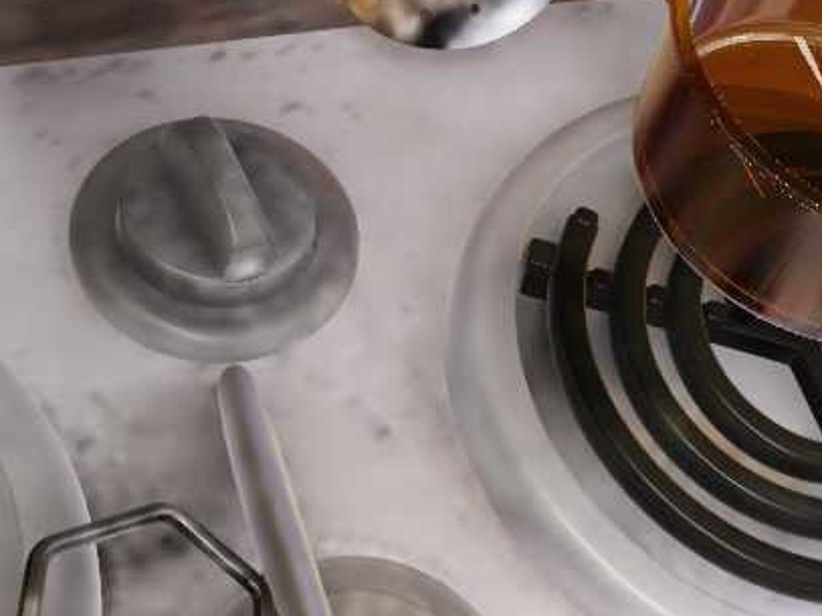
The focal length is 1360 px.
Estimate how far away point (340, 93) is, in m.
0.283
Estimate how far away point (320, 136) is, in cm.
27.6
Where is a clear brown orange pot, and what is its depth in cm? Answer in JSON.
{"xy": [802, 47], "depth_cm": 28.5}
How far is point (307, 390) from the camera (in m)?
0.246
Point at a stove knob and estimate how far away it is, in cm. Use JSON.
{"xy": [186, 239], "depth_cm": 24.4}
